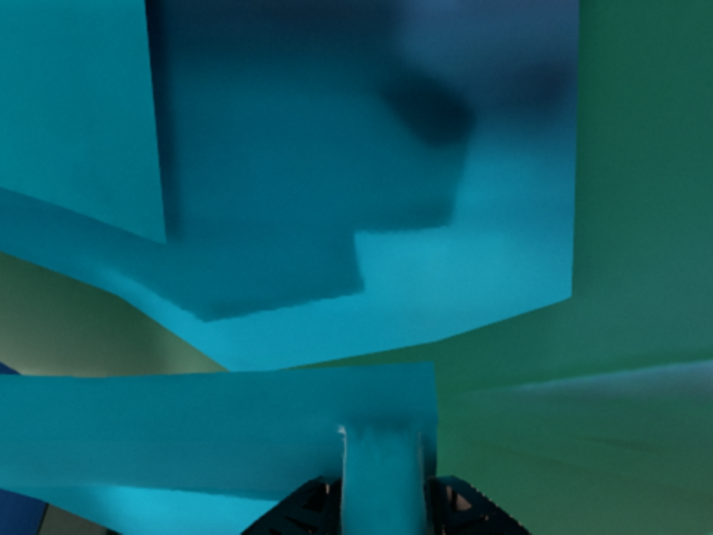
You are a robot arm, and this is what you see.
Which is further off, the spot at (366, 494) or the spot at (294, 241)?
spot at (294, 241)

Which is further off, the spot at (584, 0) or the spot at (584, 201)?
spot at (584, 201)

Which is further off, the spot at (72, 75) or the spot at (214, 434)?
spot at (72, 75)

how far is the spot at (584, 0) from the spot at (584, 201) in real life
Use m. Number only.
0.041

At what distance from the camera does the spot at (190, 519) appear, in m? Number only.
0.128

